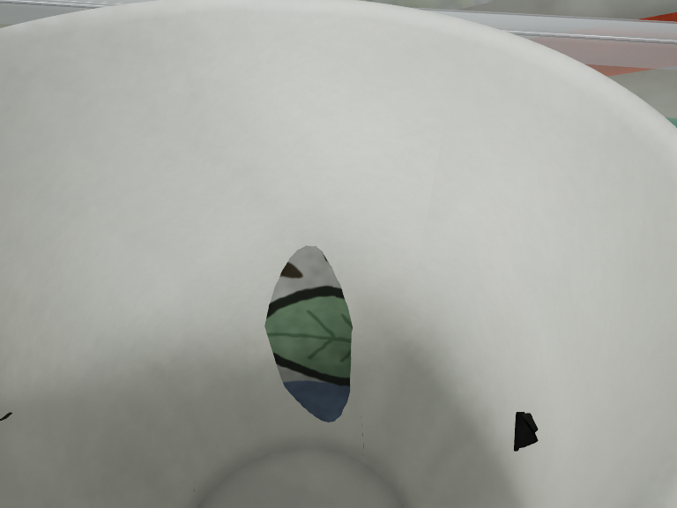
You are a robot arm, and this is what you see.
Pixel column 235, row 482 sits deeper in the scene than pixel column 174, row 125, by 0.048 metres.
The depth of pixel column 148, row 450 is 0.108 metres.
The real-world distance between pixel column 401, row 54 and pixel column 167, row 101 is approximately 0.036 metres.
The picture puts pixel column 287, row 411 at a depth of 0.133 metres.
